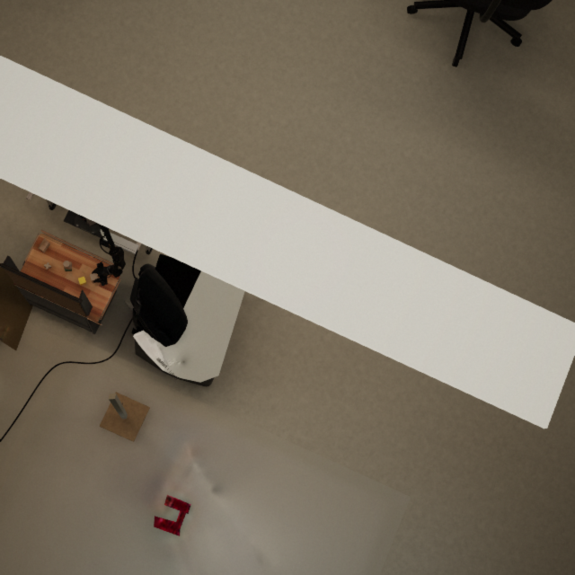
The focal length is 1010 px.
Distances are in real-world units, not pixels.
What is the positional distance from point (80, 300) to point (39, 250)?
50.7 cm

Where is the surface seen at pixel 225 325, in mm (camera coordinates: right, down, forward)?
(-273, 170, 4480)

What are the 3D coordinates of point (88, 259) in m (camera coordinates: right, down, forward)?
(-0.870, -0.124, 4.410)

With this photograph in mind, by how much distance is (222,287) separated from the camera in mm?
4509

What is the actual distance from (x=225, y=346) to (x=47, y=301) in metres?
0.808

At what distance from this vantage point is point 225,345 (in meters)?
4.463

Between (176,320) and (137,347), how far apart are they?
391mm

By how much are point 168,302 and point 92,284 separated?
347mm

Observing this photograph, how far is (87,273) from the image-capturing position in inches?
173.15

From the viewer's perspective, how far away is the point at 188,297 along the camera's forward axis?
4.486 m

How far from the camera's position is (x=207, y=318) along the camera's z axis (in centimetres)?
447.5

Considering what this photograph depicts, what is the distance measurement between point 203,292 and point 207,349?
258 millimetres

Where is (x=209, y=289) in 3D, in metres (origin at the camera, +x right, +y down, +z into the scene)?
(-0.347, 0.010, 4.501)

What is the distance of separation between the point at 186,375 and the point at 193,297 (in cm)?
34.9

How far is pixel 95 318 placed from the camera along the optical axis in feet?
14.325

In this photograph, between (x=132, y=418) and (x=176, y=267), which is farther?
(x=132, y=418)

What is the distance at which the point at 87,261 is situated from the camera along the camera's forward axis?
14.460ft

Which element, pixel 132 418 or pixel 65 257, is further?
pixel 132 418

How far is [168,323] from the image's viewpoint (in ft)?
14.314

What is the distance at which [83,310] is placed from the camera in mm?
4225
